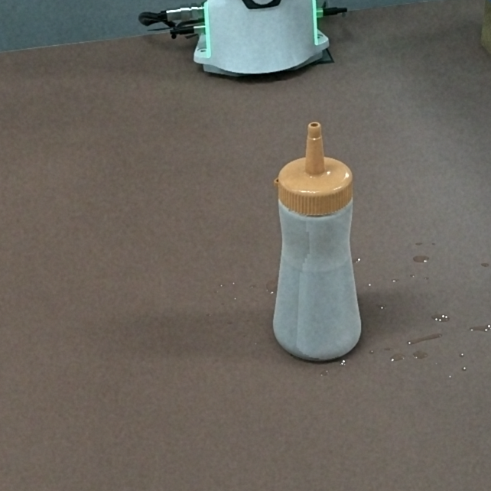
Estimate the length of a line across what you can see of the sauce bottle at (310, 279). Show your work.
Actual size ≈ 5.7 cm
Opposite edges: (278, 280), (354, 278)
Apparent size = √((354 − 278)² + (280 − 278)²) = 76 px
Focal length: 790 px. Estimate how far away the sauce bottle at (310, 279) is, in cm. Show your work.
Distance from the camera = focal length × actual size / apparent size = 790 × 5.7 / 76 = 59.2 cm
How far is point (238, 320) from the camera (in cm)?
69.0
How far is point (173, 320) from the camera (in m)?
0.700
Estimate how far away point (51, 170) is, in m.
0.952
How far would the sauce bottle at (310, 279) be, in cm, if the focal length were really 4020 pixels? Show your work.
Distance from the camera = focal length × actual size / apparent size = 4020 × 5.7 / 76 = 301.5 cm
